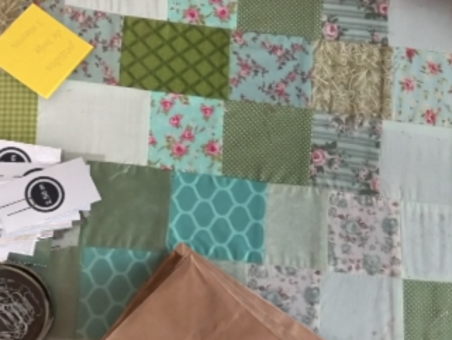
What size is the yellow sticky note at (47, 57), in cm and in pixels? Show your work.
Real size ≈ 7.8 cm
Edge pixels: (7, 28), (70, 74)
Size in the image = √((70 - 7)² + (74 - 28)²) = 78 px
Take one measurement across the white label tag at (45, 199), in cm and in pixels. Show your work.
Real size ≈ 4.6 cm
Edge pixels: (36, 172), (52, 217)
Size in the image = √((52 - 36)² + (217 - 172)²) = 48 px
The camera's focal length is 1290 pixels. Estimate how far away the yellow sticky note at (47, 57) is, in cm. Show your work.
Distance from the camera = focal length × real size / size in the image = 1290 × 7.8 / 78 = 129.0 cm
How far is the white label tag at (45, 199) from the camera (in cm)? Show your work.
Distance from the camera = focal length × real size / size in the image = 1290 × 4.6 / 48 = 123.6 cm
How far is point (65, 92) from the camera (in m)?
1.265
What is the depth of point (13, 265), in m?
1.175
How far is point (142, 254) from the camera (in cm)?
122.4
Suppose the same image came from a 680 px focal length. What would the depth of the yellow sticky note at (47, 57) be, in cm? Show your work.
Distance from the camera = focal length × real size / size in the image = 680 × 7.8 / 78 = 68.0 cm
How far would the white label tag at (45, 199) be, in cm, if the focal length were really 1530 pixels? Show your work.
Distance from the camera = focal length × real size / size in the image = 1530 × 4.6 / 48 = 146.6 cm
